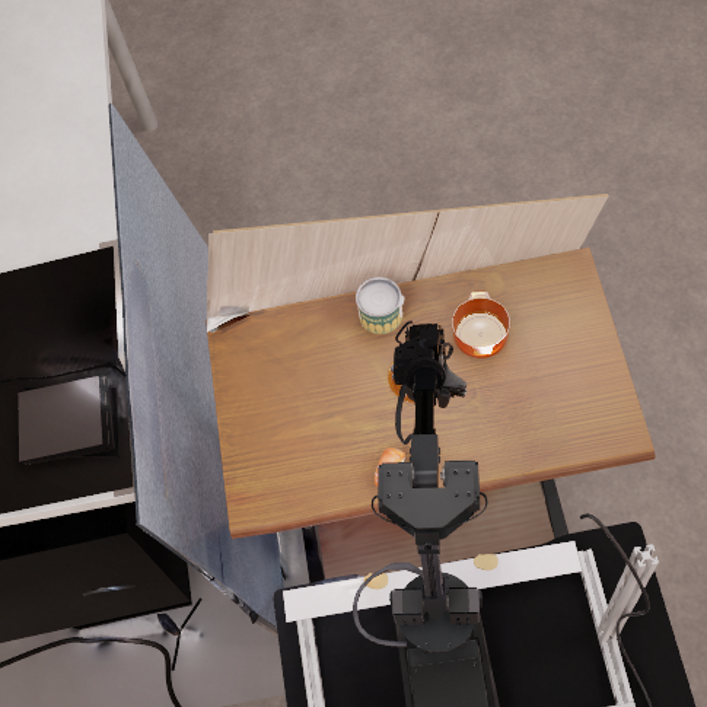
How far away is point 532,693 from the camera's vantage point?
4.488 ft

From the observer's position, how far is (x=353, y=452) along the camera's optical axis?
59.18 inches

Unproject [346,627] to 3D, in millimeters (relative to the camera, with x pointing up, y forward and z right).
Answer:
(-368, 1431, -10)

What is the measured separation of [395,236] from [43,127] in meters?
0.699

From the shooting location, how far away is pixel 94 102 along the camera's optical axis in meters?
1.836

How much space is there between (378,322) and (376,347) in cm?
4.2

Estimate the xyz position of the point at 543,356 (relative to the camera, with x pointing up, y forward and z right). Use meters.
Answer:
(-0.004, 1.544, 0.276)

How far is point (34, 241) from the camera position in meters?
1.712

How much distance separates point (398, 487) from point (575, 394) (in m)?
0.531

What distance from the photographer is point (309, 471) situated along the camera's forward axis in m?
1.497

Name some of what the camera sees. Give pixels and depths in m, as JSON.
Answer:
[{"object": "grey can lid", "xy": [372, 299], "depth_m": 1.558}, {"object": "clear orange pot", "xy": [478, 340], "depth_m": 1.563}]

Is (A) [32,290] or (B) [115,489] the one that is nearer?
(B) [115,489]

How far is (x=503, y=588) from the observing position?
1434 millimetres

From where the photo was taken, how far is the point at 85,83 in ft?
6.094

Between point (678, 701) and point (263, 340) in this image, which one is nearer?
point (678, 701)

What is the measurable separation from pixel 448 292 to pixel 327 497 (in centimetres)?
36.8

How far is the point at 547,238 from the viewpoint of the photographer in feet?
5.185

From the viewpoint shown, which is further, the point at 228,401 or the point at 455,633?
the point at 228,401
